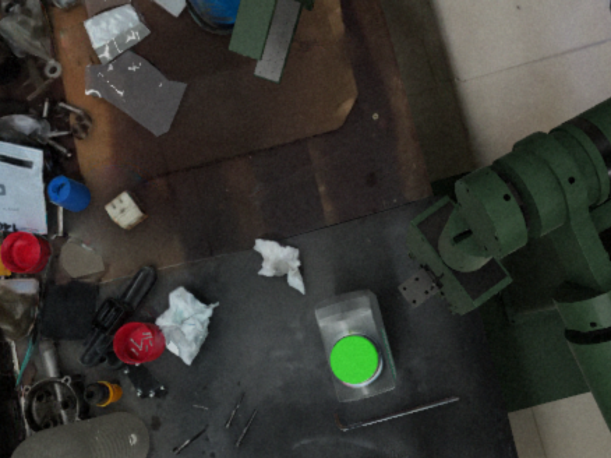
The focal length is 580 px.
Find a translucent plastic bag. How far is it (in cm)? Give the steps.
Pixel: (126, 92)
Edges: (95, 64), (175, 112)
Apparent size = sqrt((175 - 95)^2 + (112 - 64)^2) = 93 px
True size ≈ 11.9 cm
Distance from the camera = focal length * true size / apparent size = 580 * 11.9 / 93 = 74.2 cm
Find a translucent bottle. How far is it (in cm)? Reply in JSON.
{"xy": [105, 450], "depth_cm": 62.6}
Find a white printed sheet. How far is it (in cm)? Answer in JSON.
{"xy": [11, 171], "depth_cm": 72.3}
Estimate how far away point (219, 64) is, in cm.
78.2
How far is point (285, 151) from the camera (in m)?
0.763
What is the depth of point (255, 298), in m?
0.745
